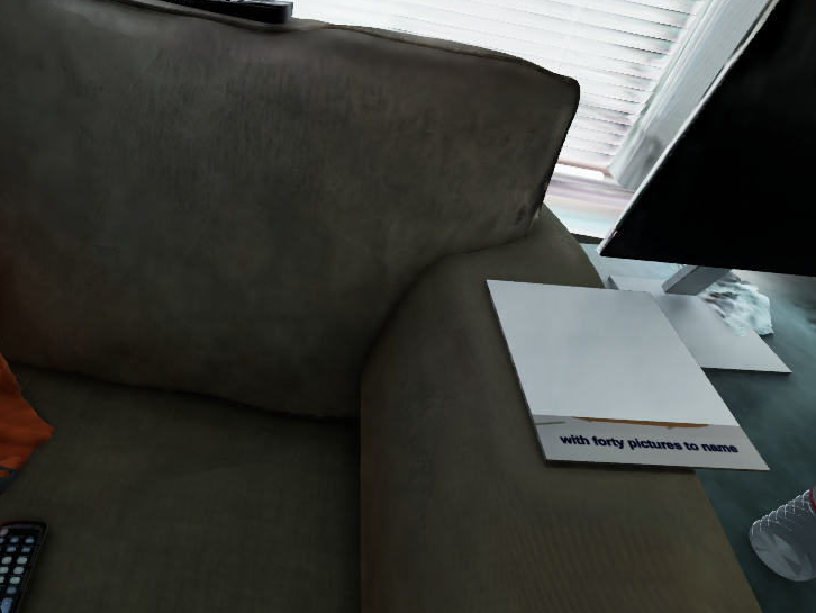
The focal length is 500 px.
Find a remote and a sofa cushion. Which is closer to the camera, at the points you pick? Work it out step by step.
Remote: at (3, 598), depth ≈ 48.5 cm
Sofa cushion: at (159, 224), depth ≈ 58.3 cm
Depths: 48.5 < 58.3
Closer to the camera: remote
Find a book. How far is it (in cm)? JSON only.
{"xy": [631, 364], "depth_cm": 49.6}
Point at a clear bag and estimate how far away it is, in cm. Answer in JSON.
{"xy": [731, 295], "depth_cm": 86.1}
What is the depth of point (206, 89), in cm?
53.9
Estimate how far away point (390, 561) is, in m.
0.448
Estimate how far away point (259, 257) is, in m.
0.591
